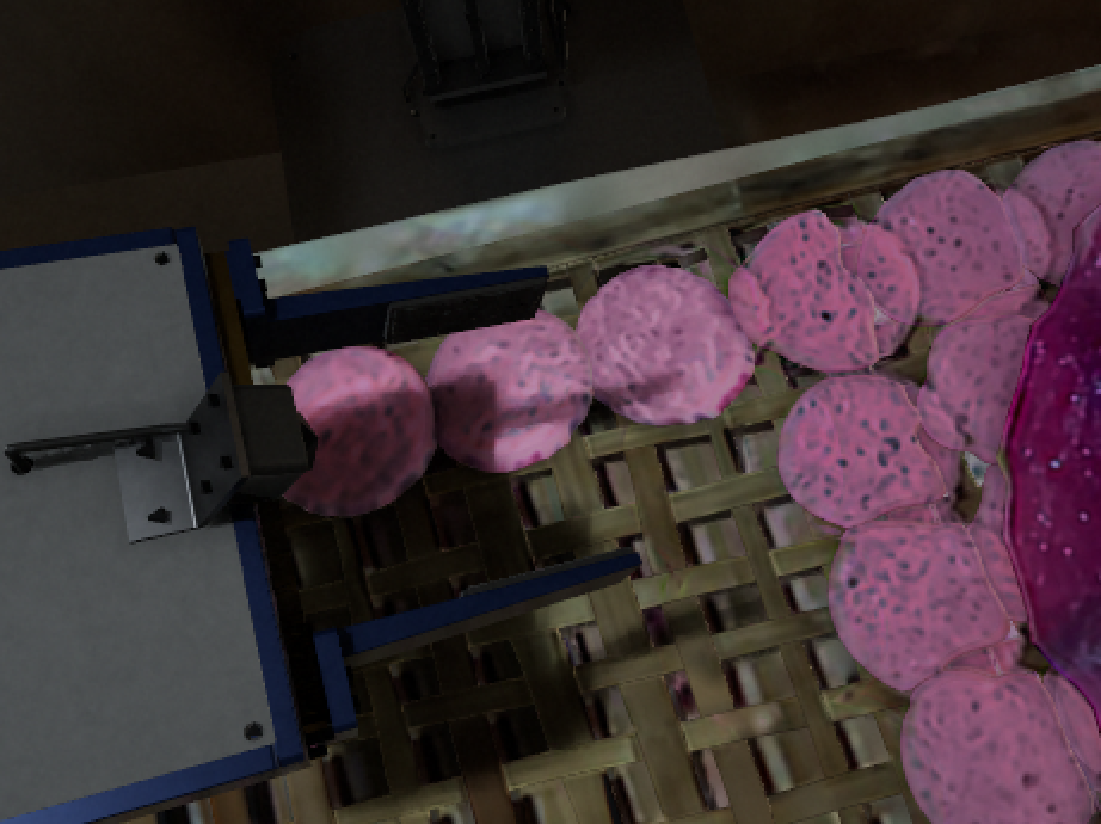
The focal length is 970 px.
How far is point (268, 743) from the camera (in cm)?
23.6
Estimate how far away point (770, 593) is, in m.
0.429
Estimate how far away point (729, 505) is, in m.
0.440
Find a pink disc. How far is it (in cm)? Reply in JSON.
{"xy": [677, 359], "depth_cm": 45.5}
